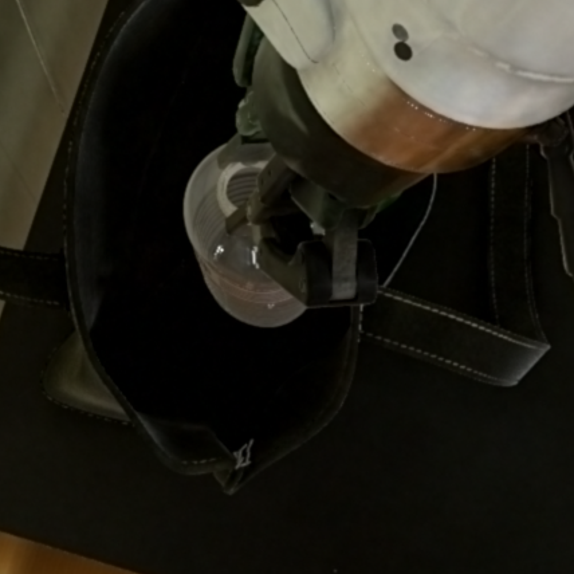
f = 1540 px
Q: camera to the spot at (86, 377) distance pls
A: ~90.0 centimeters.
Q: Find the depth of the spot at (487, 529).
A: ~109.7 centimeters.
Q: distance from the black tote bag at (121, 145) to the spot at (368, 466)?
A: ~29.2 centimeters.
